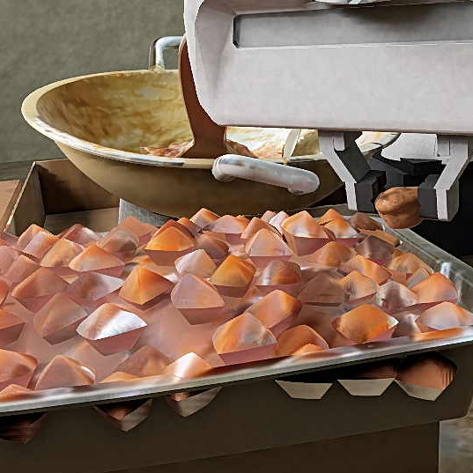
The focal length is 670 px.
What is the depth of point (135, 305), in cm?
32.8
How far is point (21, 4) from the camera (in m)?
1.944
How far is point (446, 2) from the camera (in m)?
0.261
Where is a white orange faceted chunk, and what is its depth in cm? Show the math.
Pixel: (101, 327)
Edges: (94, 311), (132, 346)
Apparent span = √((132 - 94)² + (346 - 311)²) = 52 px
Real span ≈ 2.3 cm
Distance from the camera = focal length × real span / apparent span = 670 × 2.3 / 52 = 29.6 cm
